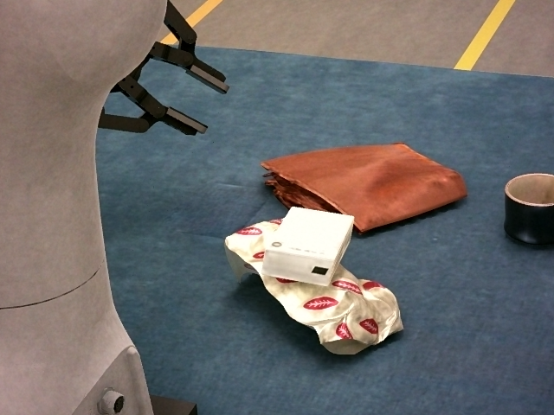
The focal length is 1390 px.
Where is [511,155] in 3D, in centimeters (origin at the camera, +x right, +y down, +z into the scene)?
(21.8, -4.9, 129.5)

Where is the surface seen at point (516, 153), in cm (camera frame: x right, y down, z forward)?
(22.4, -5.1, 129.7)

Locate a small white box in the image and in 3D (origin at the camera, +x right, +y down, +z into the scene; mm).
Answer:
(323, 241), at (35, 26, 1039)

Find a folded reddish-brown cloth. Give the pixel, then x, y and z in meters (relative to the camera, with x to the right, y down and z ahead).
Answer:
(417, 180), at (0.122, -0.024, 1.205)

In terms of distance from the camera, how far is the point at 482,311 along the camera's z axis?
41.87 inches

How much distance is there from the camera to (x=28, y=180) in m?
0.791

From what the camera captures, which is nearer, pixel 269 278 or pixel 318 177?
pixel 269 278

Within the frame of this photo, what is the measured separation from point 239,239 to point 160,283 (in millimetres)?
86

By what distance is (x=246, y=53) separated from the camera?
1.555 metres

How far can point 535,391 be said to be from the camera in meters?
0.971

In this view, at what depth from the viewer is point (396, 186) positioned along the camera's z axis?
1.197m

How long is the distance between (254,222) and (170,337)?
0.185 meters

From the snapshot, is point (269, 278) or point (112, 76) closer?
point (112, 76)

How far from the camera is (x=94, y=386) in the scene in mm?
861

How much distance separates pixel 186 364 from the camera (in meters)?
1.024

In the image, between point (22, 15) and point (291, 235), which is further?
point (291, 235)

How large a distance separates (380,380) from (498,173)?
1.110 feet

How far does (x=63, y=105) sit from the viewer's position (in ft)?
2.466

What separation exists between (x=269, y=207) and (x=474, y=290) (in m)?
0.223
